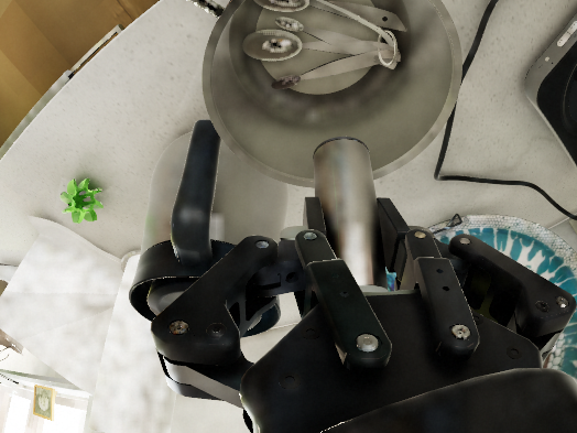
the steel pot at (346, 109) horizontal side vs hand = right
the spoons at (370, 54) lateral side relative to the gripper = right
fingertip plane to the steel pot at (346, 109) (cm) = 17.0
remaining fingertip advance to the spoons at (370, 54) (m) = 0.153
